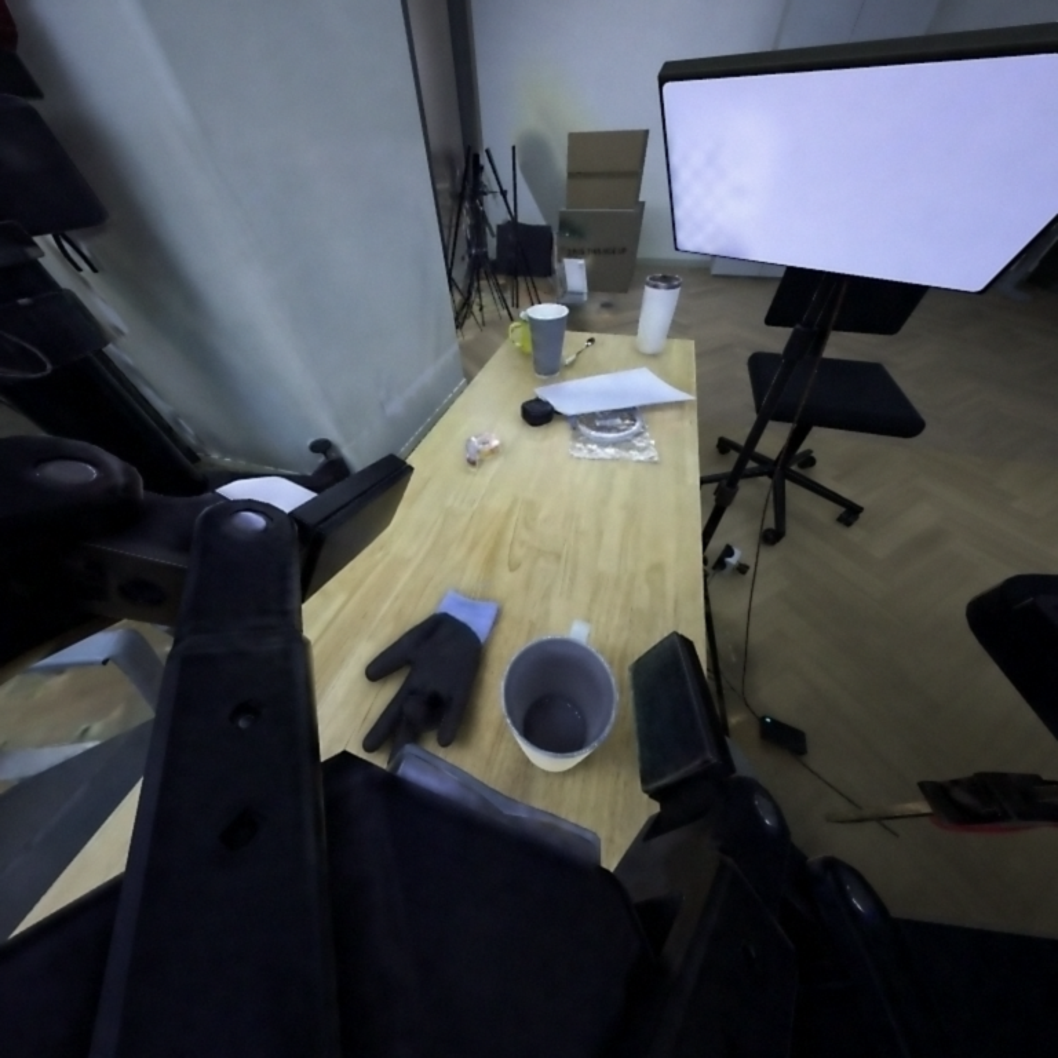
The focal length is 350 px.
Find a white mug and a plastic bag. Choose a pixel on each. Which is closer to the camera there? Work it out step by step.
White mug: pixel (554, 734), depth ≈ 34.1 cm
Plastic bag: pixel (593, 440), depth ≈ 66.1 cm
Comparison: 34.1 < 66.1
Closer: white mug
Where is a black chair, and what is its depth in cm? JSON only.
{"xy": [836, 396], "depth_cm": 113.1}
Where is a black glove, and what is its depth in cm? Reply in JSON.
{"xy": [433, 685], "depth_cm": 37.1}
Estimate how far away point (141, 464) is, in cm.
105.9
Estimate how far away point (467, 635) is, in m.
0.407
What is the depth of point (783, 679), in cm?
102.3
